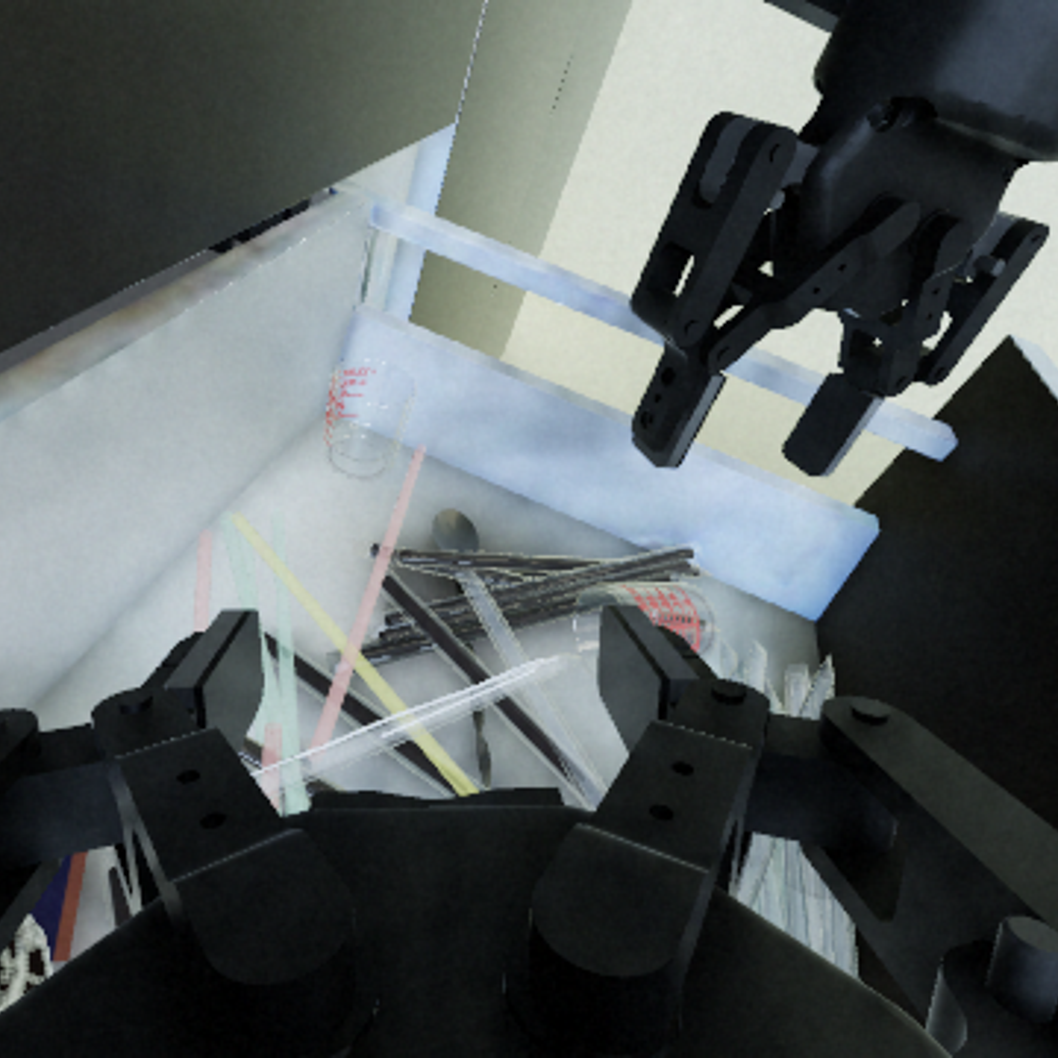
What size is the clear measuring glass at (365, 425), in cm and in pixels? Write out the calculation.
Physical size ≈ 6.6 cm
Opposite edges: (355, 478), (379, 358)
Apparent size = √((379 − 355)² + (478 − 358)²) = 122 px
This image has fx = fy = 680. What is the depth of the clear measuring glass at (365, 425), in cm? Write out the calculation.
Depth = focal length × physical size ÷ apparent size = 680 × 6.6 ÷ 122 = 36.8 cm
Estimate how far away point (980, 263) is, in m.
0.236
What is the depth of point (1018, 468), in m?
0.281
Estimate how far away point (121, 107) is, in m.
0.138
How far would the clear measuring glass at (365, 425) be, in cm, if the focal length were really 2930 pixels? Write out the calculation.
Depth = focal length × physical size ÷ apparent size = 2930 × 6.6 ÷ 122 = 158.5 cm
